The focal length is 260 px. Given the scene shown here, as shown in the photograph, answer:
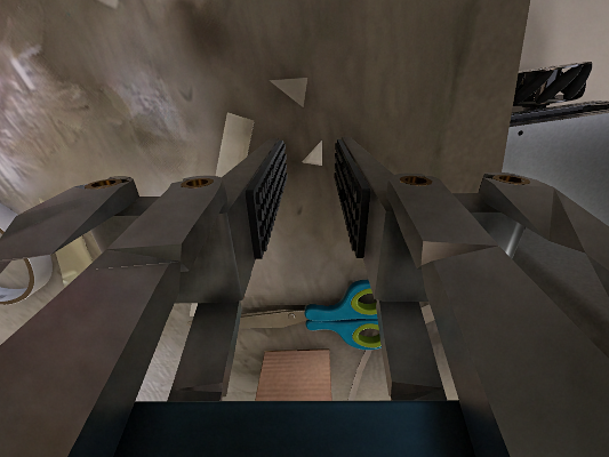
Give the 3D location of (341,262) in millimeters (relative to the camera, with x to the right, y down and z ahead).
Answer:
(25, 23, 175)

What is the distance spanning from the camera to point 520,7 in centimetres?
10.9

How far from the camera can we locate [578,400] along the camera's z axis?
14mm

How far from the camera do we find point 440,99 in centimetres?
12.7

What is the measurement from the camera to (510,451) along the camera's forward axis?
0.040 ft

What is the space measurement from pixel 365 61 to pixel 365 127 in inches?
1.16

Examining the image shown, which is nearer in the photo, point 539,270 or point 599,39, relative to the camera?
point 539,270

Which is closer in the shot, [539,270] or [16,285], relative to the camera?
[16,285]

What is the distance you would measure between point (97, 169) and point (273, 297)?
0.134m

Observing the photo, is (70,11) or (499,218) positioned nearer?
(499,218)

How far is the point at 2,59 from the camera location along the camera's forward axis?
0.420 feet

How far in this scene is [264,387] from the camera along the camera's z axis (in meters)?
0.190

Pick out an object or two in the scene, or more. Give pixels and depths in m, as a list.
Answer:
- triangular scrap (297, 89): 0.125 m

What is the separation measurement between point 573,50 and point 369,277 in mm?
1102

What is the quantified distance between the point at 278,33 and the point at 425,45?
0.067 meters

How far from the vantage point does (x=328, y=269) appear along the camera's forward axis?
178mm

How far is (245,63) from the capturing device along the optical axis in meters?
0.124

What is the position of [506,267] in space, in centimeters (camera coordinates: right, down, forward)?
(2.0, 0.4, 2.5)
